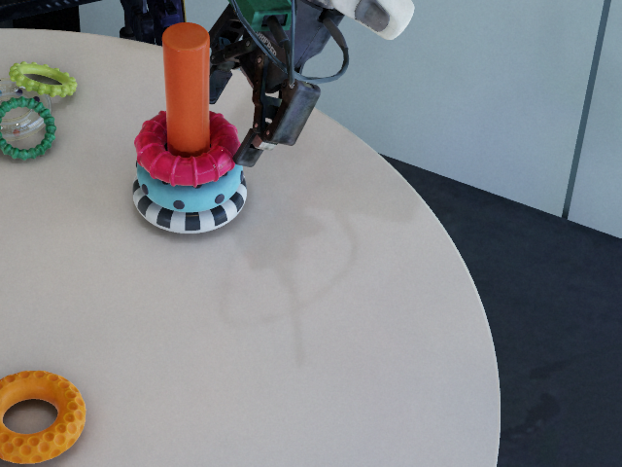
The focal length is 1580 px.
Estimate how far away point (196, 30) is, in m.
1.348
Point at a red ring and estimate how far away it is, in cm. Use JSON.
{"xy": [183, 176], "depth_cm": 139.4}
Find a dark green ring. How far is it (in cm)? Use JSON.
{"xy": [48, 122], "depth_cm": 152.0}
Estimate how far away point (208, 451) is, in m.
1.273
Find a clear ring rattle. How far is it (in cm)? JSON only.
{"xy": [21, 123], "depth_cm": 151.6}
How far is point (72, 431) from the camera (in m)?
1.260
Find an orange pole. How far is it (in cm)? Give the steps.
Position in the image: (181, 66)
Edges: (165, 89), (208, 89)
Span in pixels = 208 - 165 = 43 px
Physical span: about 3.8 cm
Depth = focal length * physical span / span in pixels = 1580 * 3.8 / 43 = 139.6 cm
